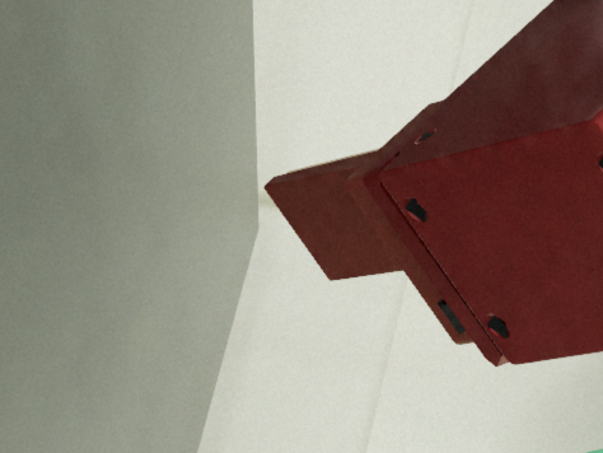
how far past the point at (1, 182) is the point at (182, 250), depth-wise
Answer in centimetres. A rough figure will do. Number only.
Answer:
32
Depth check: is the point at (31, 36) in front of the point at (400, 192) from the camera's point of view? Return a boolean.
Answer:
False
The point at (248, 162) and the point at (523, 309): which is further from the camera?
Answer:
point at (248, 162)
